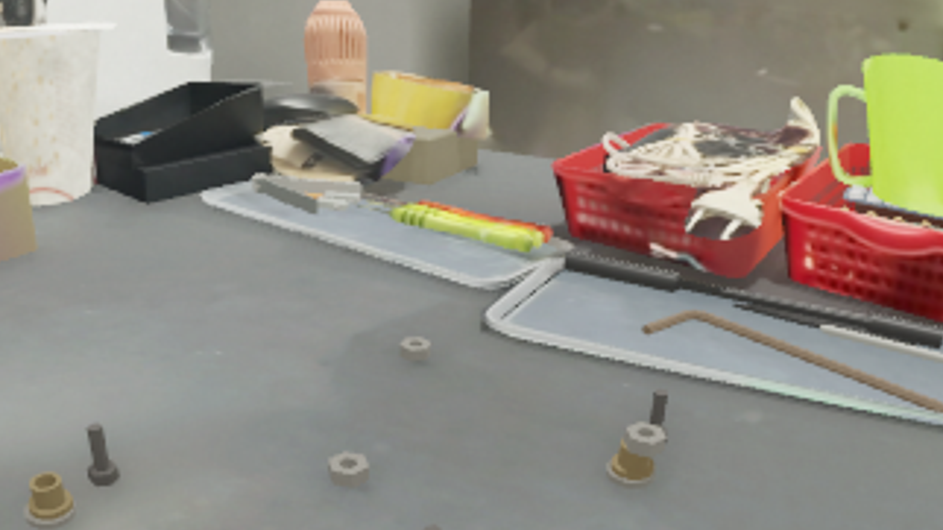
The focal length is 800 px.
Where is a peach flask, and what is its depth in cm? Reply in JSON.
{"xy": [335, 48], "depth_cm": 68.4}
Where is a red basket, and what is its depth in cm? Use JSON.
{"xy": [941, 262], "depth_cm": 32.8}
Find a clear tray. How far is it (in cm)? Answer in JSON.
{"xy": [449, 247], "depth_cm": 44.6}
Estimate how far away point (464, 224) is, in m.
0.458
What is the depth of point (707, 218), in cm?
36.3
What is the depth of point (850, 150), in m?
0.478
